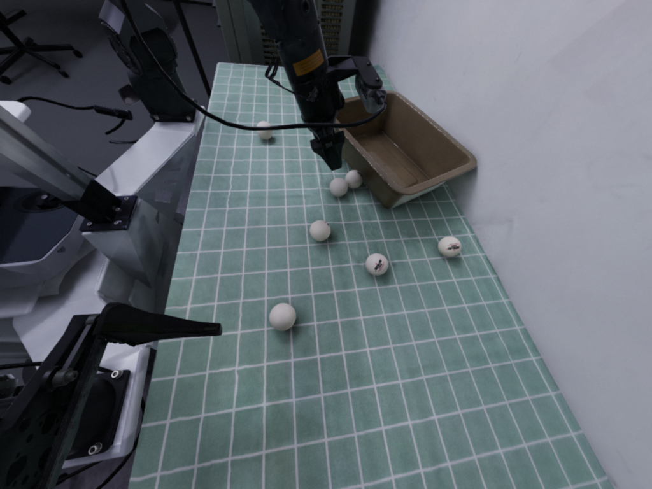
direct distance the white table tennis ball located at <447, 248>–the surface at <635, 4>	34.1 cm
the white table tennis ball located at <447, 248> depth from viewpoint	38.5 cm
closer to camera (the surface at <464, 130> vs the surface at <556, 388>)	The surface at <556, 388>
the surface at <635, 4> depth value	22.5 cm
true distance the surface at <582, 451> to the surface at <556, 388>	7.3 cm
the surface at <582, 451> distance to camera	28.3 cm
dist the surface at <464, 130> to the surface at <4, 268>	88.5 cm
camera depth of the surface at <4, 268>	31.7 cm
